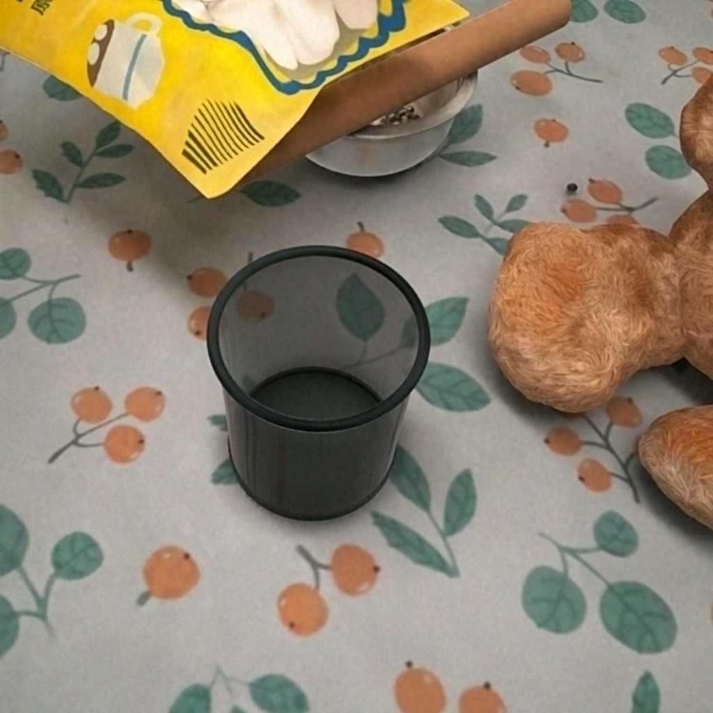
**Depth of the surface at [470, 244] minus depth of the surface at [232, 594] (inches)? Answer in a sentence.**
The surface at [470, 244] sits 5.0 inches further back.

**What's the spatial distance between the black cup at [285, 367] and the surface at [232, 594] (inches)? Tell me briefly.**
Estimated: 4.6 inches.

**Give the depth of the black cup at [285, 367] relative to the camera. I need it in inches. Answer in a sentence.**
That's 16.9 inches.

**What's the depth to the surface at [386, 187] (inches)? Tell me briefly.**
Roughly 20.5 inches from the viewpoint.

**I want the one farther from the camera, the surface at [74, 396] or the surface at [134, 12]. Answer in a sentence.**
The surface at [74, 396] is the more distant one.

